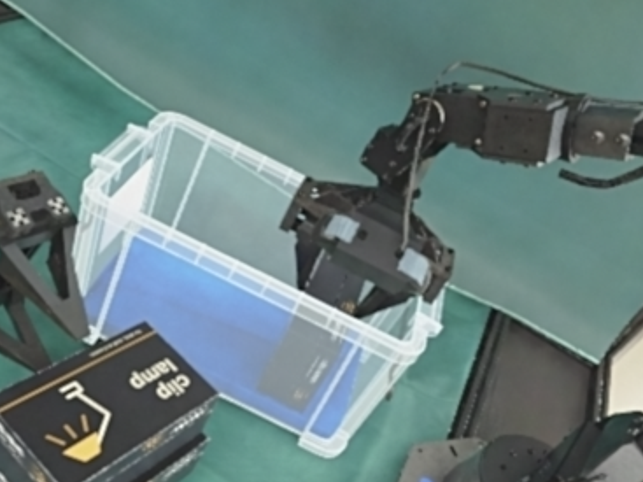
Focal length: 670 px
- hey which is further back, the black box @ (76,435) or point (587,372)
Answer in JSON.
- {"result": "point (587,372)"}
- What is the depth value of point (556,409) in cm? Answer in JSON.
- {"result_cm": 83.3}
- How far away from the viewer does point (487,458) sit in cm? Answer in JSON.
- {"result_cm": 56.8}
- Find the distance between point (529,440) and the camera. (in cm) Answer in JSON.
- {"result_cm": 60.8}
